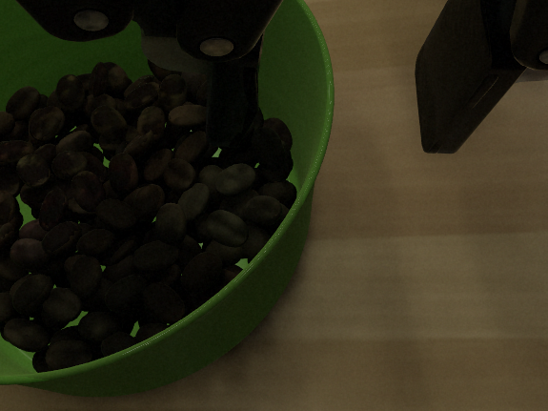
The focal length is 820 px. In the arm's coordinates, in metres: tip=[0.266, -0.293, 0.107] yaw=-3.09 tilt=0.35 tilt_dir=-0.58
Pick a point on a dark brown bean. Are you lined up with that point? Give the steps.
Dark brown bean: pixel (59, 299)
Spot straight below the gripper: (350, 214)
Offset right in the picture ~ -0.067 m
Offset up in the picture ~ -0.025 m
Picture right, in the arm's axes = (cos(yaw), sin(yaw)) = (cos(-3.09), sin(-3.09)) = (-0.999, -0.052)
Picture up, in the arm's axes = (-sin(yaw), cos(yaw)) = (0.052, -0.999)
Move = offset right * picture right + offset up * picture up = -0.067 * (-0.999, -0.052) + (-0.025) * (0.052, -0.999) = (0.066, 0.028) m
Target = tip + move = (0.266, -0.293) + (0.066, 0.028) = (0.332, -0.265) m
Length of the move = sqrt(0.066**2 + 0.028**2) = 0.072 m
Lined up (within 0.02 m)? 0.072 >= 0.02, so no
